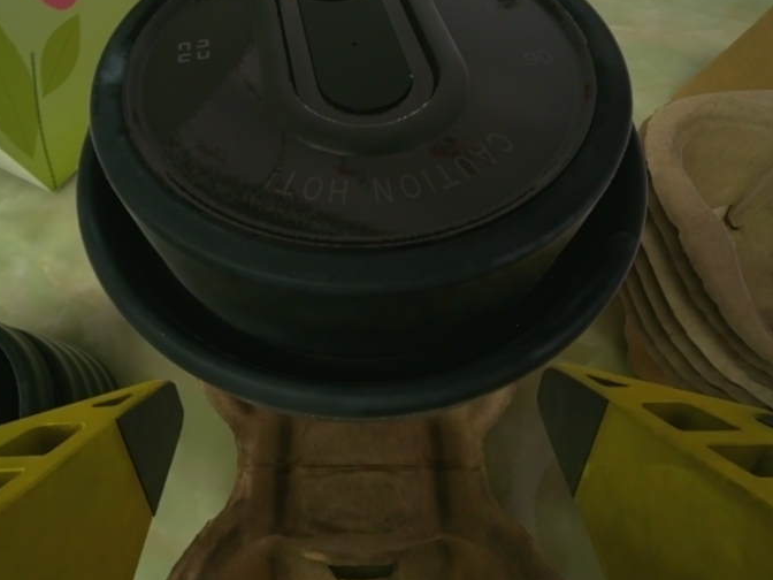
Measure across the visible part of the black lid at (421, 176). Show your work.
Physical size ≈ 8.5 cm
Edges: (76, 176), (646, 176)
Size in the image = 646 - 76 = 570 px
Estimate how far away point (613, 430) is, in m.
0.069
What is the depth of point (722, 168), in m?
0.131
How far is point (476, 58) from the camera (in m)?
0.049
